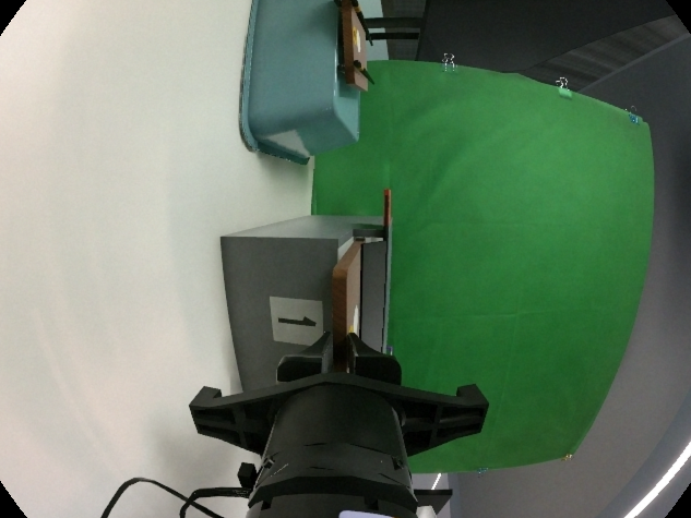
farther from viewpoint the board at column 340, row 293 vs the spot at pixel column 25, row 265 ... the board at column 340, row 293
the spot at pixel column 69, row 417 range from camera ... 8.2 centimetres
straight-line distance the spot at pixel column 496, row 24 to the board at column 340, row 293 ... 98.0 centimetres
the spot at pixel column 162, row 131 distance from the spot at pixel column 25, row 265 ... 12.5 centimetres
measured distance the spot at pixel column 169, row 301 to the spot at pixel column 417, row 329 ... 47.2 centimetres
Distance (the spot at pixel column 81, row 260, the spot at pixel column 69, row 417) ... 8.7 centimetres
